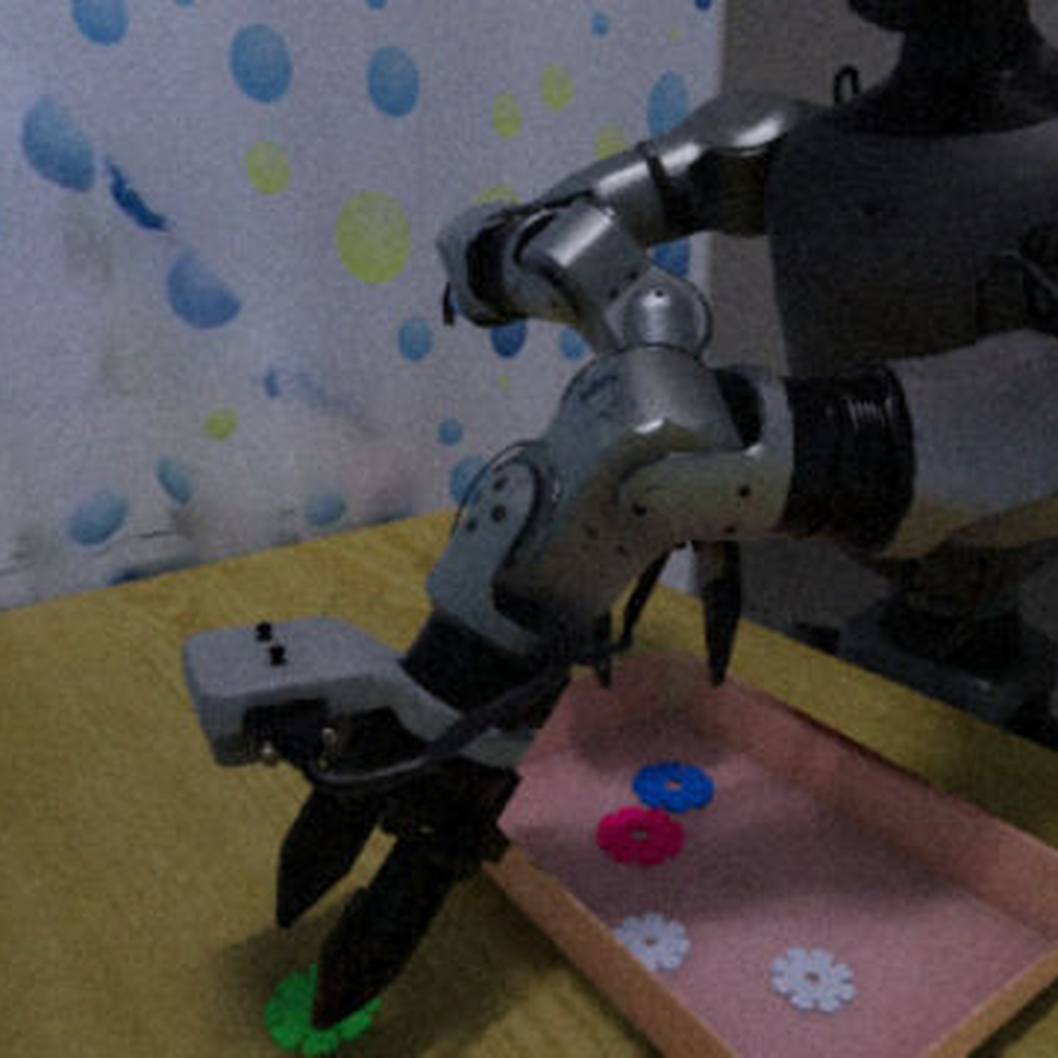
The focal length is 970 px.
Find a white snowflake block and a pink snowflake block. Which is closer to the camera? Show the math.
White snowflake block: at (821, 991), depth ≈ 36.9 cm
Pink snowflake block: at (624, 847), depth ≈ 44.7 cm
Comparison: 36.9 < 44.7
Closer to the camera: white snowflake block
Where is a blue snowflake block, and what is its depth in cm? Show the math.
Position in the image: (645, 780)
Edges: (632, 787), (714, 787)
Size in pixels = 714 - 632 = 82 px
Actual size ≈ 4.2 cm
Depth = focal length × actual size / size in pixels = 970 × 4.2 / 82 = 49.7 cm
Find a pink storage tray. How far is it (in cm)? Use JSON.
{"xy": [903, 883], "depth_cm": 42.9}
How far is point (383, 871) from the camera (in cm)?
31.4
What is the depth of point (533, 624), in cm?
37.2
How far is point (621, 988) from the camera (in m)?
0.353
